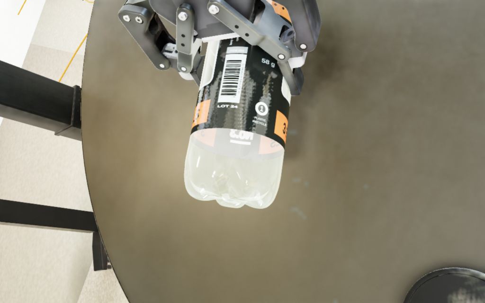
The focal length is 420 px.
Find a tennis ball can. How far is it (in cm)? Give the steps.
Location: (240, 169)
Endpoints: (194, 114), (286, 132)
Apparent size = √((286 - 194)² + (132 - 114)²) = 94 px
True size ≈ 7.0 cm
Depth = focal length · true size / apparent size = 420 · 7.0 / 94 = 31.3 cm
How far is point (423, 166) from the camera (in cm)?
31.4
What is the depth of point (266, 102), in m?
0.303
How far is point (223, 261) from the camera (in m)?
0.413
